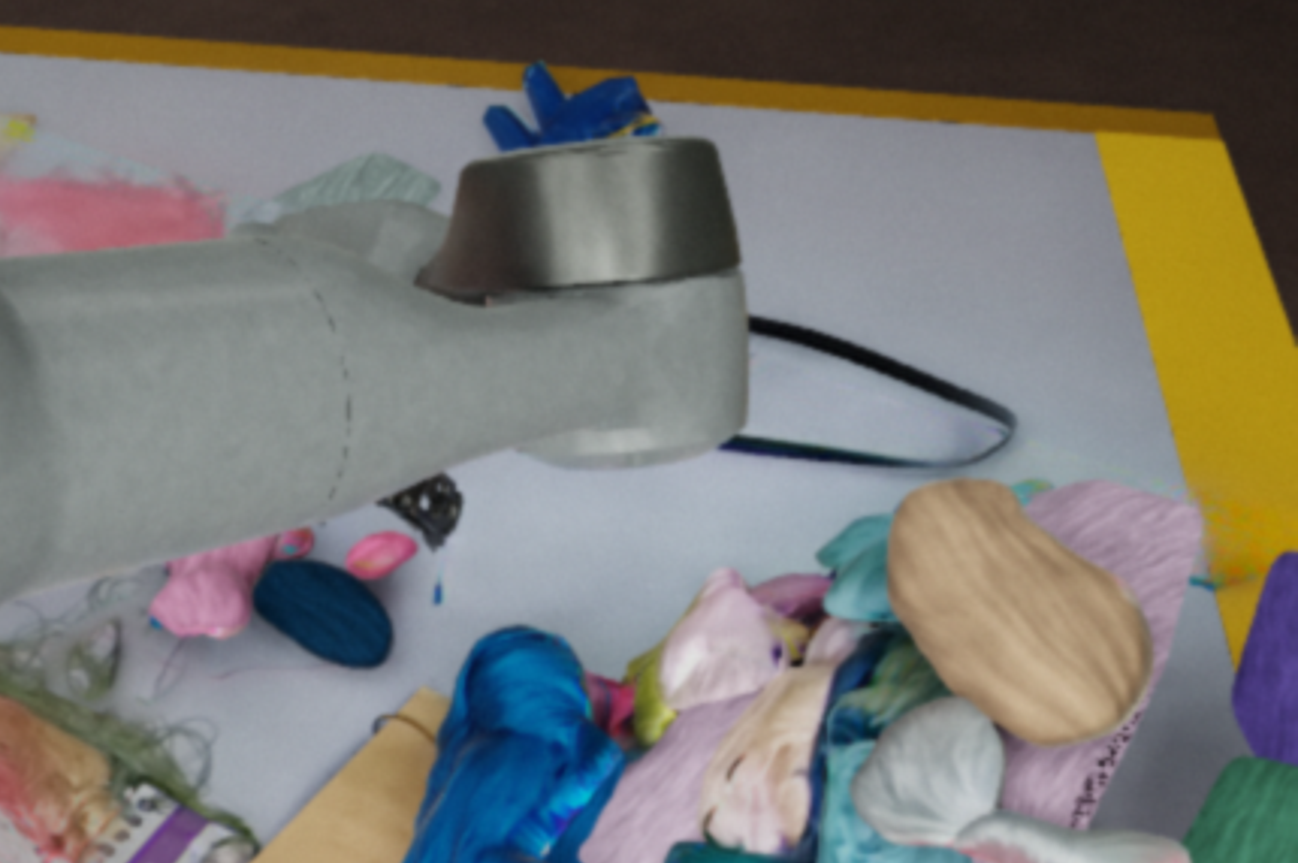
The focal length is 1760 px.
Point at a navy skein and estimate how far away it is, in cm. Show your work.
Location: (294, 608)
Edges: (260, 578), (395, 645)
Size in the image = √((395 - 260)² + (645 - 578)²) = 151 px
True size ≈ 11.1 cm
Depth = focal length · true size / size in the image = 1760 · 11.1 / 151 = 129.4 cm
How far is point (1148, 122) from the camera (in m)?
1.76
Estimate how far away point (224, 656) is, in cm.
122.4
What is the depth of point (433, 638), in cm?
124.2
